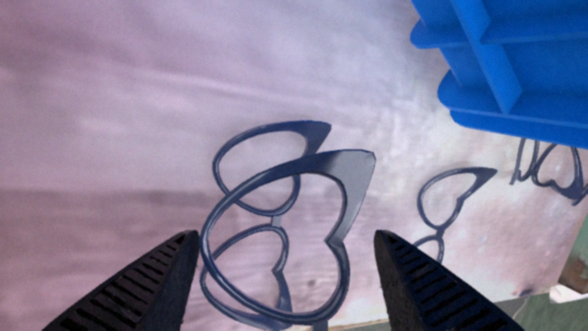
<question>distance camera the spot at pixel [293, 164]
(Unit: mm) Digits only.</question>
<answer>107</answer>
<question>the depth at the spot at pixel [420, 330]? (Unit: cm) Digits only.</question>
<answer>7.9</answer>
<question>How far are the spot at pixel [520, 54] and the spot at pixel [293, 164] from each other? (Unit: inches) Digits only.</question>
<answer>5.4</answer>
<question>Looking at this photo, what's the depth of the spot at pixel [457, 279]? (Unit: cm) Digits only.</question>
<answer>9.1</answer>
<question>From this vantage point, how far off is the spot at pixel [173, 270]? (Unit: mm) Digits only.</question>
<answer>94</answer>
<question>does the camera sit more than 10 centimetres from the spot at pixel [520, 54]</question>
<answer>yes</answer>
